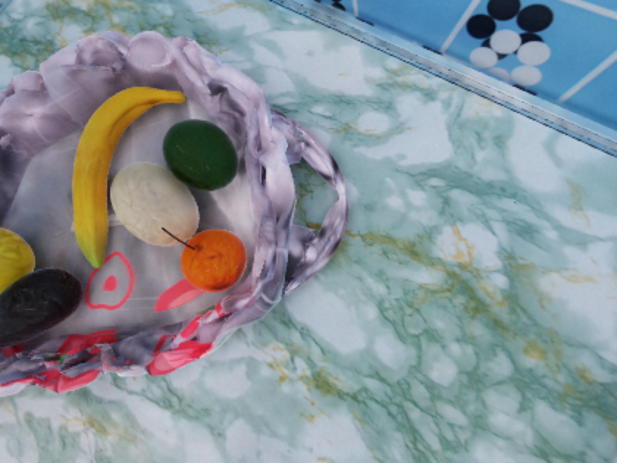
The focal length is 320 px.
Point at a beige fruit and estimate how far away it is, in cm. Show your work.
Position in the image: (172, 203)
Edges: (128, 230), (179, 180)
Span in pixels = √((179 − 128)² + (230 − 180)²) = 71 px
Real span ≈ 5.9 cm
Depth = focal length × real span / span in pixels = 320 × 5.9 / 71 = 26.6 cm
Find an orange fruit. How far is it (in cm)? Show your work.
Position in the image: (219, 256)
Edges: (203, 290), (204, 231)
Span in pixels = √((204 − 203)² + (290 − 231)²) = 59 px
Real span ≈ 4.7 cm
Depth = focal length × real span / span in pixels = 320 × 4.7 / 59 = 25.5 cm
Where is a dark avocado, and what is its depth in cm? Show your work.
Position in the image: (9, 316)
Edges: (13, 282), (42, 333)
Span in pixels = √((42 − 13)² + (333 − 282)²) = 59 px
Real span ≈ 5.1 cm
Depth = focal length × real span / span in pixels = 320 × 5.1 / 59 = 27.7 cm
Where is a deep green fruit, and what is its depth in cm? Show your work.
Position in the image: (188, 153)
Edges: (163, 155), (237, 155)
Span in pixels = 237 − 163 = 74 px
Real span ≈ 6.2 cm
Depth = focal length × real span / span in pixels = 320 × 6.2 / 74 = 26.8 cm
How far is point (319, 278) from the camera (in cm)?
27.7
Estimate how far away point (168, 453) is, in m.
0.263
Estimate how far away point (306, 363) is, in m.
0.263
